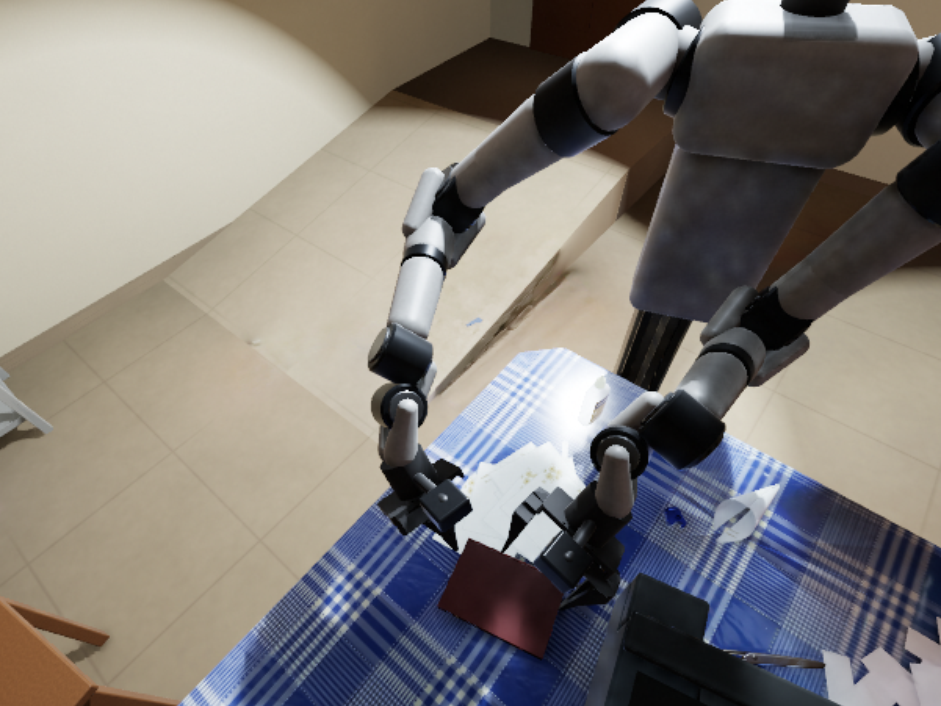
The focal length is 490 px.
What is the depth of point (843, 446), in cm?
160.6
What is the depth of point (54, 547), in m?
1.53
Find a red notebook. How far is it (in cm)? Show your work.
Pixel: (520, 590)
Opposite edges: (453, 571), (554, 621)
Size in the image = √((554 − 453)² + (621 − 571)²) = 113 px
Physical size ≈ 14.9 cm
Distance = focal length × physical size / size in the image = 490 × 14.9 / 113 = 64.6 cm
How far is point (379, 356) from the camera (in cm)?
55.7
